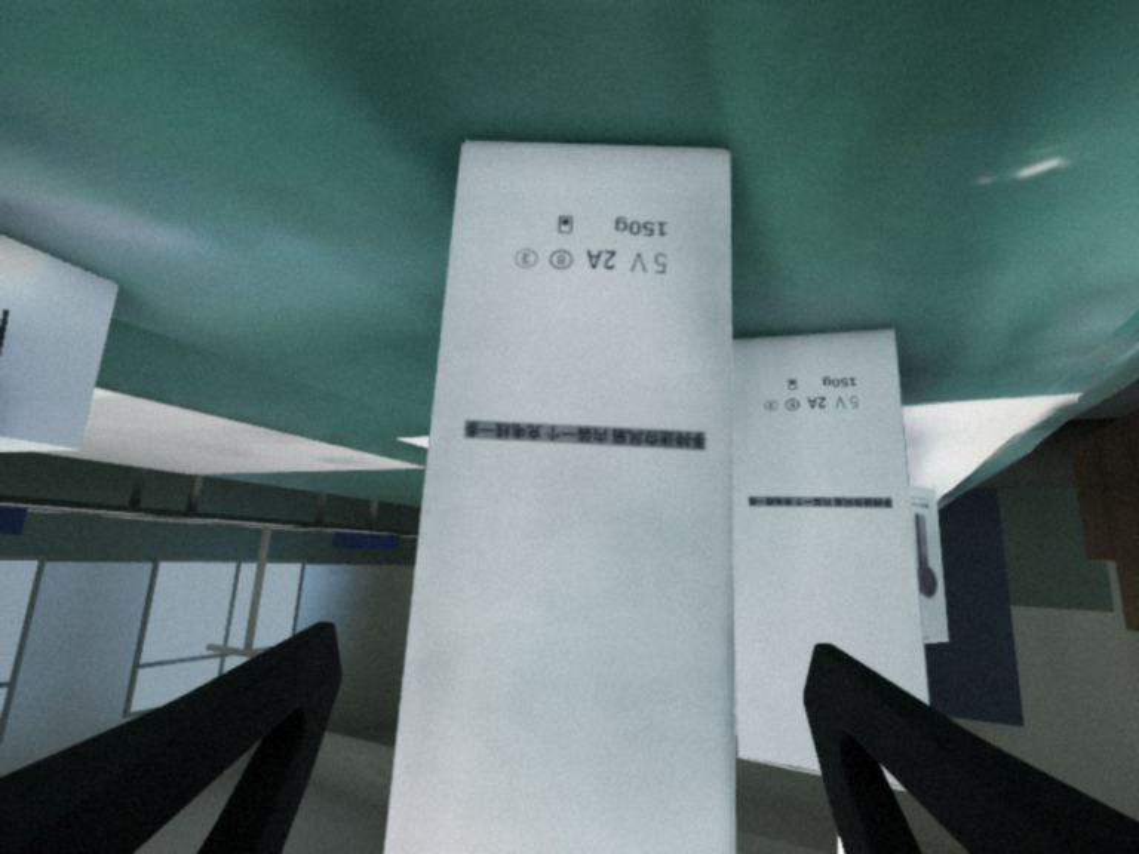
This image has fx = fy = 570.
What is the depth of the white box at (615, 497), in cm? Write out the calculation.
Physical size ≈ 6.8 cm
Edges: (423, 497), (732, 497)
Size in the image = 732 − 423 = 309 px
Distance from the camera = focal length × physical size / size in the image = 570 × 6.8 / 309 = 12.5 cm
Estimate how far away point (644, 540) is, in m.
0.12
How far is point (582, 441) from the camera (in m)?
0.13
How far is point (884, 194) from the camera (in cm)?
16.1
